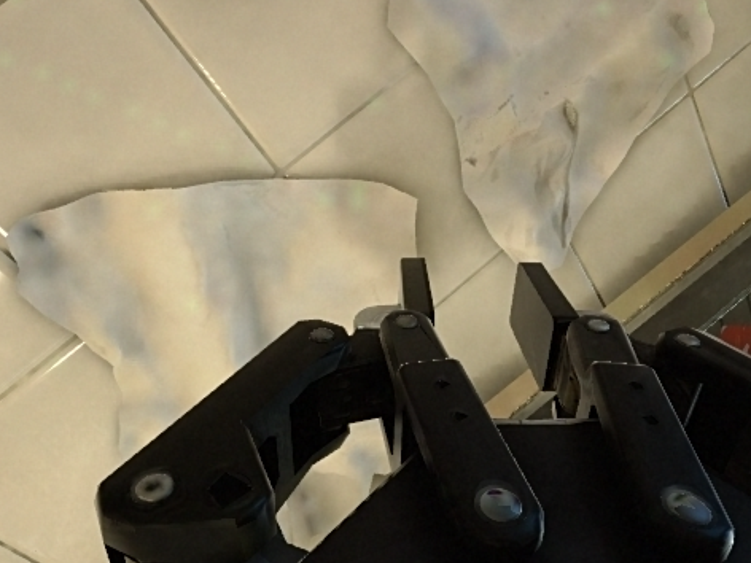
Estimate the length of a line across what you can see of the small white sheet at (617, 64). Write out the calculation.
Physical size: about 14.4 cm
Endpoints: (458, 140), (712, 20)
Size in pixels = sqrt((712 - 458)^2 + (140 - 20)^2) = 281 px
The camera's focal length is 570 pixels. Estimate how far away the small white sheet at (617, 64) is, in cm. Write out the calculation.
Depth = focal length * physical size / size in pixels = 570 * 14.4 / 281 = 29.2 cm
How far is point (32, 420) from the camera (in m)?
0.266
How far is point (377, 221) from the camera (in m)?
0.277
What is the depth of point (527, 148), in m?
0.298
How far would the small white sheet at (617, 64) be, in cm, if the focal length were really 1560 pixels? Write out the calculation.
Depth = focal length * physical size / size in pixels = 1560 * 14.4 / 281 = 79.9 cm
